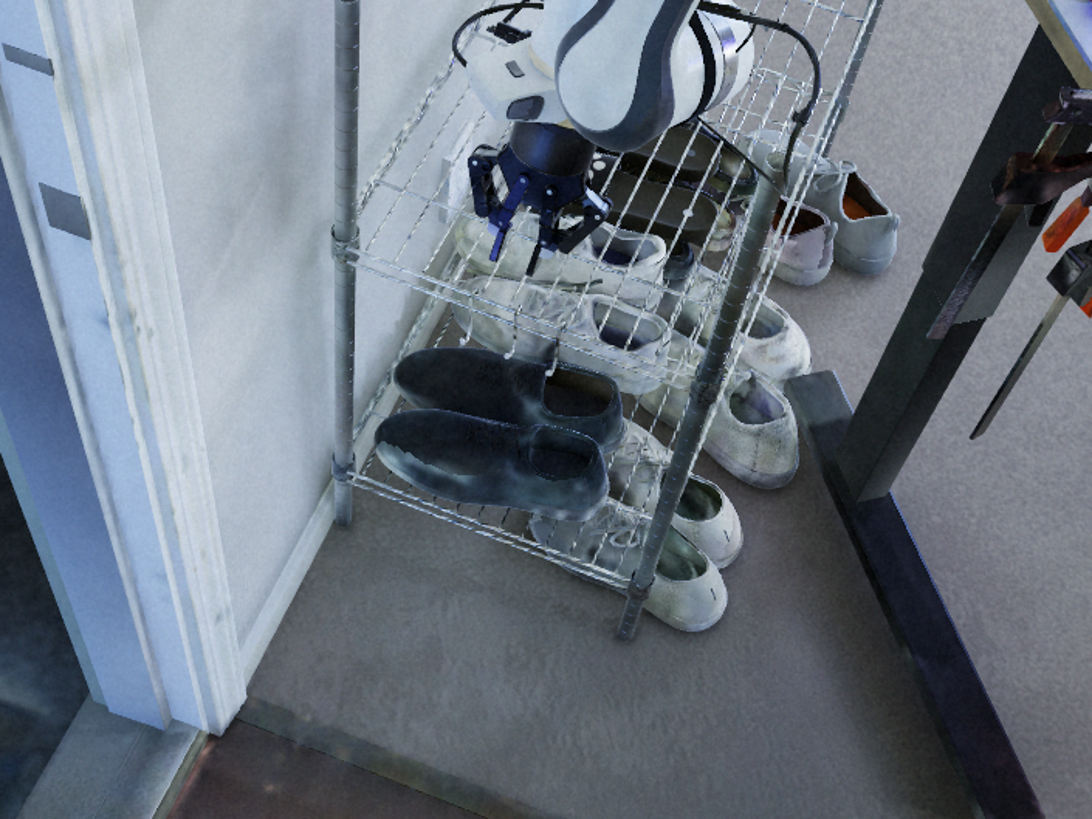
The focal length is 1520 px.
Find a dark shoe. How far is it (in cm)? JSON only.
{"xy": [515, 462], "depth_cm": 179.5}
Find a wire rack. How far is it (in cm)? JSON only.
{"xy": [750, 231], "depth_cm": 127.4}
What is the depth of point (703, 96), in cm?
115.5
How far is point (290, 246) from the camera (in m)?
1.444
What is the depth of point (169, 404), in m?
1.246
